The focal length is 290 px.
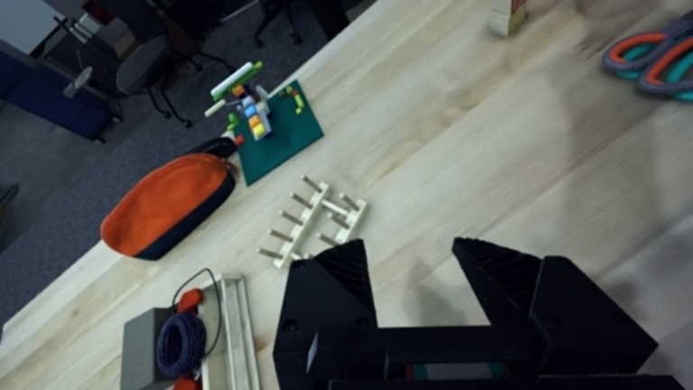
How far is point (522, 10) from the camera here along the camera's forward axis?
377 millimetres

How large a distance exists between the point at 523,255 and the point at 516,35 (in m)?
0.361

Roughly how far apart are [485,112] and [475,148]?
53 mm

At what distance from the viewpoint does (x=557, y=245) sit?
0.943 ft

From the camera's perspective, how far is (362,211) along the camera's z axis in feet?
1.223

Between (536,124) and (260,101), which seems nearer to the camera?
(536,124)

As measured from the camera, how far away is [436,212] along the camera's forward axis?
349 millimetres

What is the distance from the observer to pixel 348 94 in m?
0.483

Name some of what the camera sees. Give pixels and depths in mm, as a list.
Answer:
- green toy brick baseplate [263, 129]: 433 mm
- wooden dish rack [351, 227]: 369 mm
- dark coiled cord [190, 330]: 356 mm
- grey scissors [659, 55]: 296 mm

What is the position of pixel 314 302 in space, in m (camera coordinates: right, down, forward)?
(-0.014, 0.048, 0.128)

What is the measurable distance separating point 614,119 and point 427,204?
212 millimetres

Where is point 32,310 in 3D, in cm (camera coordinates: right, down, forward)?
(-68.4, 25.0, 63.3)

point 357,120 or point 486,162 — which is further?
point 357,120

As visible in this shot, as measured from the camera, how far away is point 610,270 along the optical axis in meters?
0.264

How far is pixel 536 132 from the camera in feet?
1.103

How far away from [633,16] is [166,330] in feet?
2.231

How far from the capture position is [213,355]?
1.223ft
